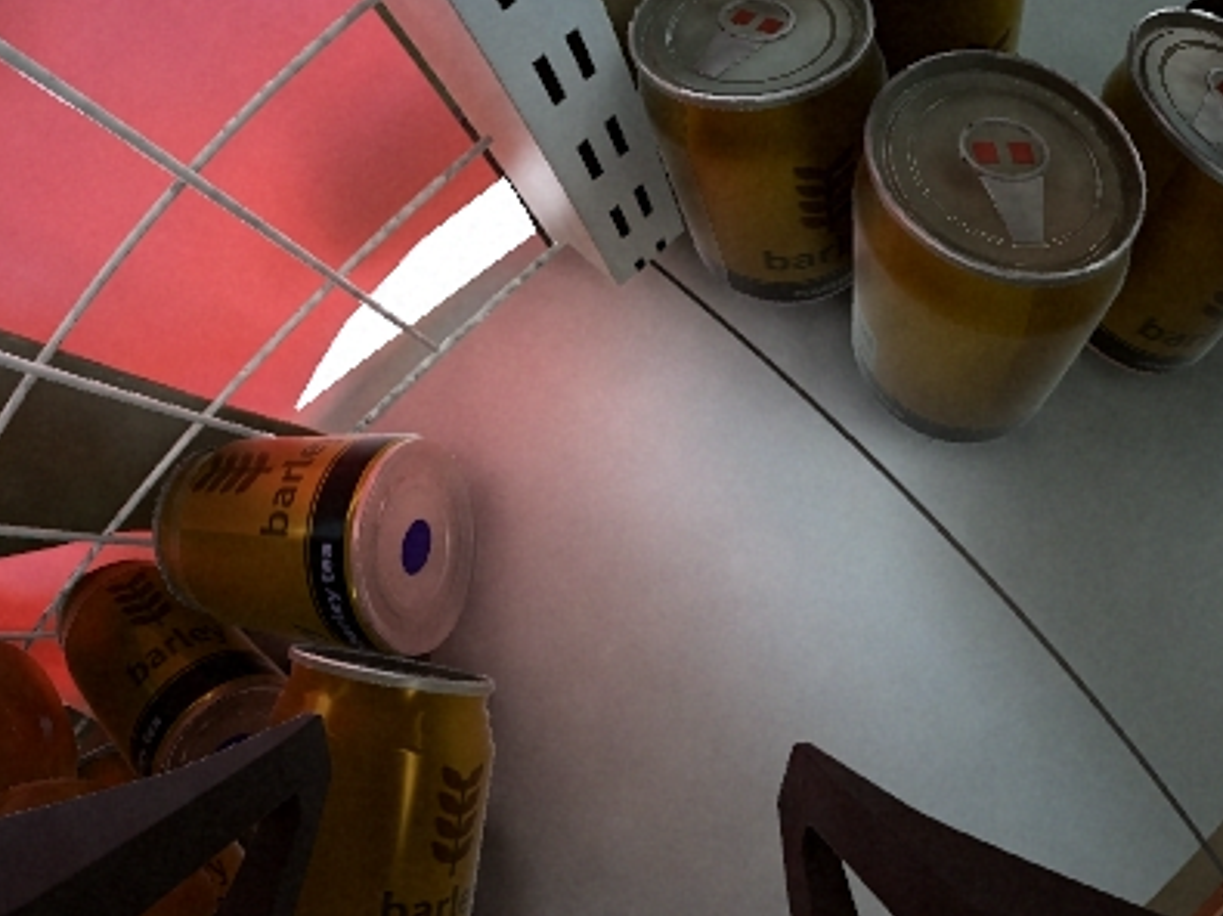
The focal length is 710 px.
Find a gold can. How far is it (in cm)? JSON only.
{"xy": [320, 543], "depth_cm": 17.6}
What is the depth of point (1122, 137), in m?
0.100
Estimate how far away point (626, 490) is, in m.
0.219
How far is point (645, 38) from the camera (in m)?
0.154
